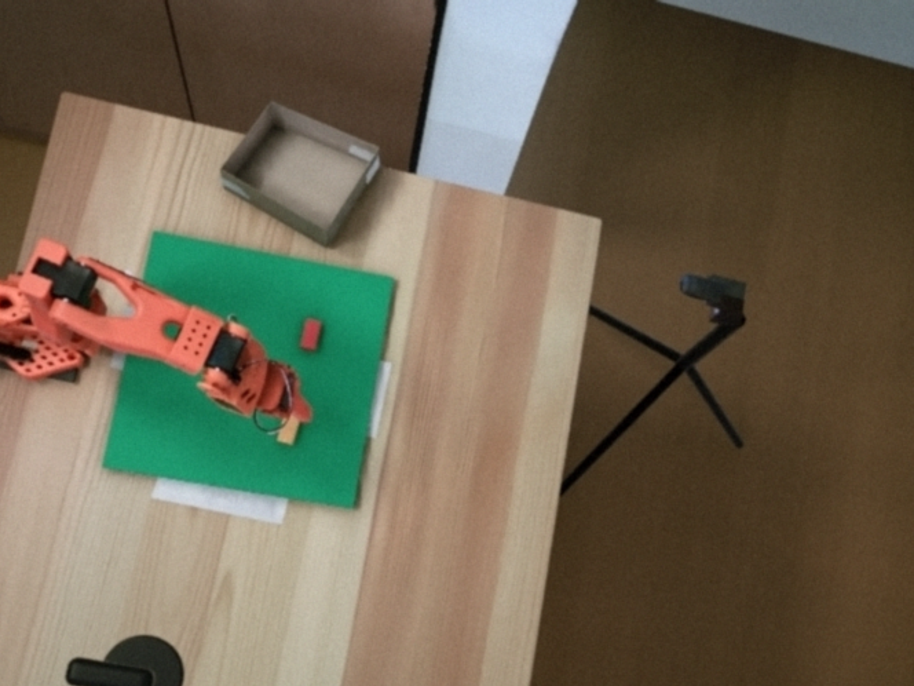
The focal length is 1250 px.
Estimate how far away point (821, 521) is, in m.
2.180
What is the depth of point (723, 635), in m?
2.113
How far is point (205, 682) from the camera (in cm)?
124.5
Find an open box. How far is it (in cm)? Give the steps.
Location: (282, 182)
Edges: (245, 135), (356, 200)
Size in pixels = √((356 - 245)² + (200 - 135)²) = 129 px
Physical size ≈ 13.1 cm
Depth = focal length × physical size / size in pixels = 1250 × 13.1 / 129 = 126.9 cm
